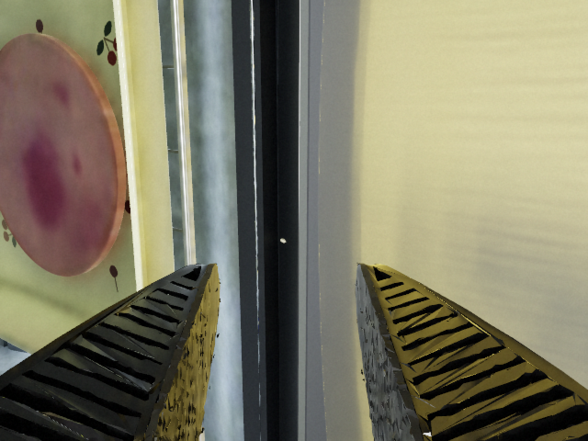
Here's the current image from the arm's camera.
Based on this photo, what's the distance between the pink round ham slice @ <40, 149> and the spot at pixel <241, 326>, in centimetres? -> Straight line: 9.7 cm.
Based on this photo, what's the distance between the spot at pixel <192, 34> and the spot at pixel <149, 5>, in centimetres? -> Straight line: 4.3 cm.
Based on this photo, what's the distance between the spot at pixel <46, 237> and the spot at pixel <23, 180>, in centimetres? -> Straight line: 2.4 cm.
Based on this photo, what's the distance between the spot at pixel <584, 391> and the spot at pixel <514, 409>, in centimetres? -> Straight line: 1.0 cm.
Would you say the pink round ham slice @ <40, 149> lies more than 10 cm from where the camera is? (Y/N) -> Y
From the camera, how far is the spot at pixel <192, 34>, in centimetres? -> Around 20.3 cm.
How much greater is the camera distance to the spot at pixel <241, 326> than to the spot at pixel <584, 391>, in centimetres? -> About 12.9 cm further away.
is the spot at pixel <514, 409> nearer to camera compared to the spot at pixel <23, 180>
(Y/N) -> Y
